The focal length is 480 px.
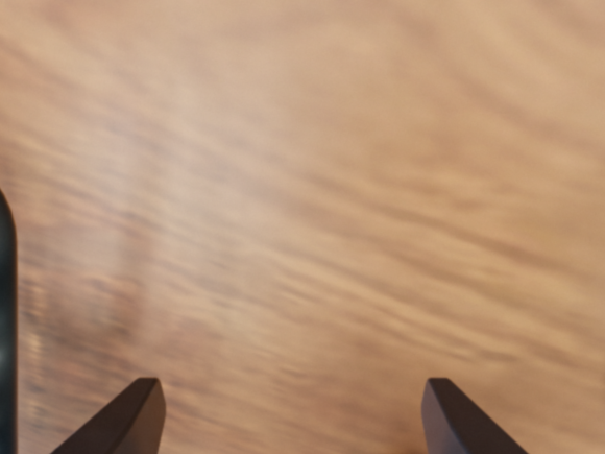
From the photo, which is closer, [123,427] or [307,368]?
[123,427]

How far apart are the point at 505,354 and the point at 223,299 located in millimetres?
76

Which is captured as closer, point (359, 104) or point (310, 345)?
point (359, 104)

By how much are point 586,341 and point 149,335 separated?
11.8 cm

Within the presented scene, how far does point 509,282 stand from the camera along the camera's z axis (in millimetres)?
113

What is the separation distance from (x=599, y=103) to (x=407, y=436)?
4.16 inches

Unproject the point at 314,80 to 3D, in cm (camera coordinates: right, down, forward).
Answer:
(0.2, -3.0, 9.8)

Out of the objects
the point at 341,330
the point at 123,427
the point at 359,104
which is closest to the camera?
the point at 123,427

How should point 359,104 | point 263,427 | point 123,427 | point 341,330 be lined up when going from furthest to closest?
point 263,427 → point 341,330 → point 359,104 → point 123,427

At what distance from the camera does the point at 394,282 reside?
119 mm

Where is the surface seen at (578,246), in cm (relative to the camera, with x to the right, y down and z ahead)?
(6.1, 0.4, 10.6)

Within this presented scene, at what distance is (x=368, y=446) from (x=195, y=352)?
0.062 m

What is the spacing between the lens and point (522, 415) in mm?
134

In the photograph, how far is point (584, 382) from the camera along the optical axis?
0.124 m

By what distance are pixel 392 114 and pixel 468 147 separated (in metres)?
0.017

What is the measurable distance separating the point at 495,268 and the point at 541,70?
1.78 inches

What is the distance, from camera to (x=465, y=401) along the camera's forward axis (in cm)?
8.2

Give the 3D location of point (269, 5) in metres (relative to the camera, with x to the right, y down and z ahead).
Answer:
(-0.006, -0.043, 0.092)

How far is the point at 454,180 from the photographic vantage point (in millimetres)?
103

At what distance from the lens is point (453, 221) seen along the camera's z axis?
0.108 meters

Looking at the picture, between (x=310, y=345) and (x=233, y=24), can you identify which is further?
(x=310, y=345)

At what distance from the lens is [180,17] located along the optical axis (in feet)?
0.315

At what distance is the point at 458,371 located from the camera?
0.424 feet
